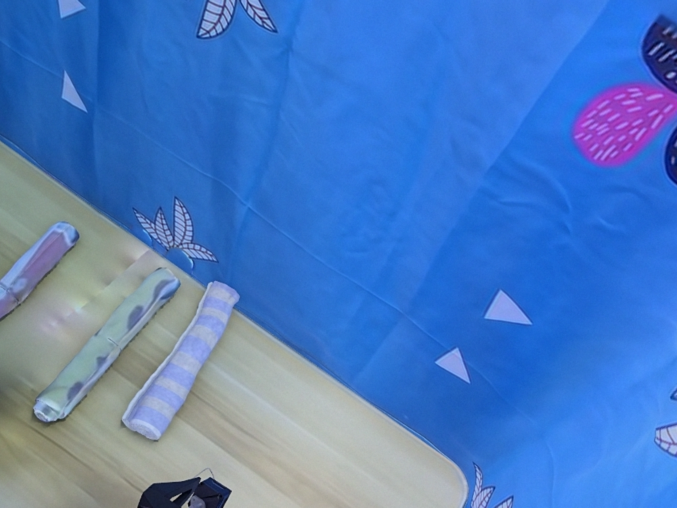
Give me the range from the camera to the green patterned rolled towel at pixel 136,312. Give it in mm. Answer: 935 mm.
If you measured straight from pixel 60,198 to the pink rolled towel at pixel 62,242 with a ruler, what would you get in mm? Answer: 108 mm.
Depth reading at pixel 159,431 in mm? Answer: 863 mm.
What depth would a depth sensor at the camera report for the pink rolled towel at pixel 62,242 in mm? Answer: 971 mm.
